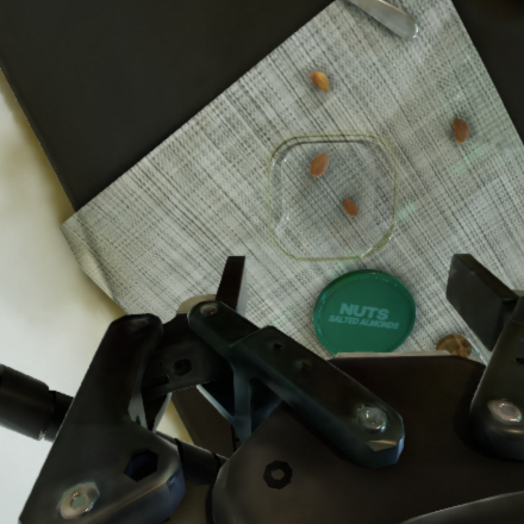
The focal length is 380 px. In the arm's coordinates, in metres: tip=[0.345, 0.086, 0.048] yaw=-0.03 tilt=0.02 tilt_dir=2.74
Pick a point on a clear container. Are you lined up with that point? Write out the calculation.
Clear container: at (297, 217)
Spot straight below the gripper: (317, 191)
Offset right in the picture ≈ -0.015 m
Offset up in the picture ≈ -0.020 m
Picture right, in the arm's axes = (cos(yaw), sin(yaw)) = (cos(-0.03), sin(-0.03)) = (1.000, -0.030)
Picture up, in the arm's axes = (-sin(yaw), cos(yaw)) = (0.030, 1.000)
Move = offset right × picture right + offset up × picture up = -0.015 × (1.000, -0.030) + (-0.020) × (0.030, 1.000) = (-0.016, -0.020) m
New position = tip + move = (0.345, 0.086) + (-0.016, -0.020) = (0.329, 0.066) m
Distance to move = √((-0.016)² + (-0.020)²) = 0.026 m
Lined up (within 0.02 m)? 0.026 ≥ 0.02, so no
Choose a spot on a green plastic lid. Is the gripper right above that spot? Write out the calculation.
Green plastic lid: at (382, 311)
Spot straight below the gripper: (317, 191)
Offset right in the picture ≈ 0.058 m
Offset up in the picture ≈ -0.102 m
Picture right, in the arm's axes = (cos(yaw), sin(yaw)) = (cos(-0.03), sin(-0.03)) = (1.000, -0.030)
Picture up, in the arm's axes = (-sin(yaw), cos(yaw)) = (0.030, 1.000)
Move = offset right × picture right + offset up × picture up = 0.058 × (1.000, -0.030) + (-0.102) × (0.030, 1.000) = (0.055, -0.104) m
New position = tip + move = (0.345, 0.086) + (0.055, -0.104) = (0.400, -0.018) m
Distance to move = √(0.055² + (-0.104)²) = 0.118 m
Lined up (within 0.02 m)? 0.118 ≥ 0.02, so no
